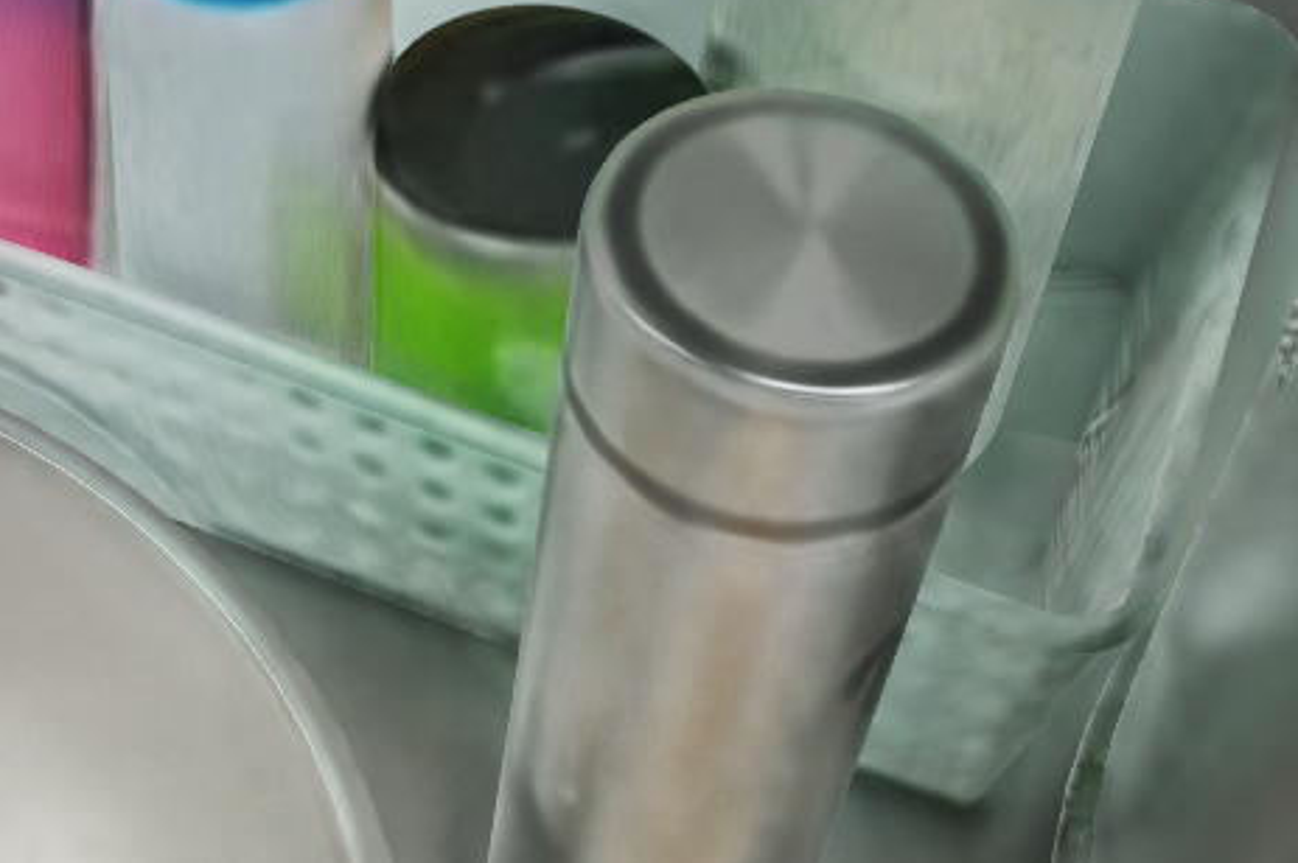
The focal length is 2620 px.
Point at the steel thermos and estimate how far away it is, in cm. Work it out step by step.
Location: (663, 844)
Endpoints: (535, 546), (916, 601)
Apparent size = √((916 - 535)² + (601 - 546)²) = 385 px
True size ≈ 6.1 cm
Depth = focal length · true size / apparent size = 2620 · 6.1 / 385 = 41.5 cm
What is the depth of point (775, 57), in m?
0.549
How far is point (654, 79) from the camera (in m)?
0.550
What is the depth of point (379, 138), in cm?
53.9
